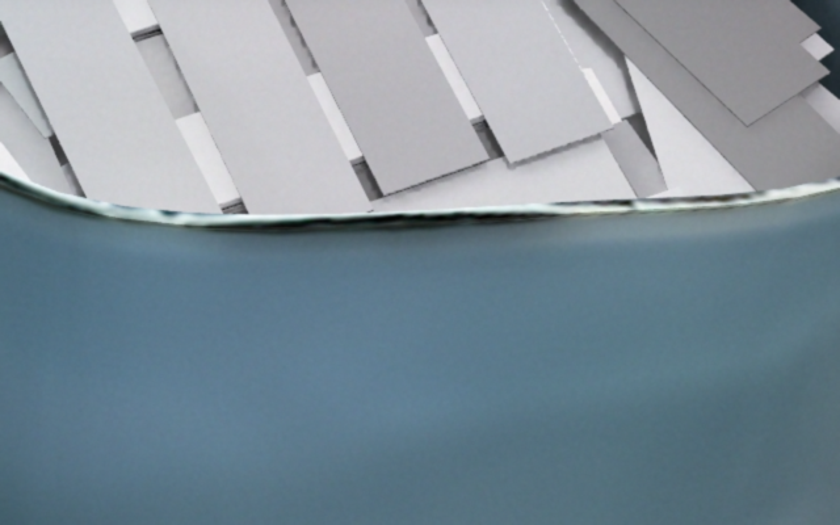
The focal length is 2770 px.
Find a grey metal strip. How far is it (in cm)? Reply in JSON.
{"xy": [362, 74], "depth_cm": 88.4}
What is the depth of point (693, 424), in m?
0.77
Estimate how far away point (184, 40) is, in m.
0.89
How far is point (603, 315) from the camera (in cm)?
71.4
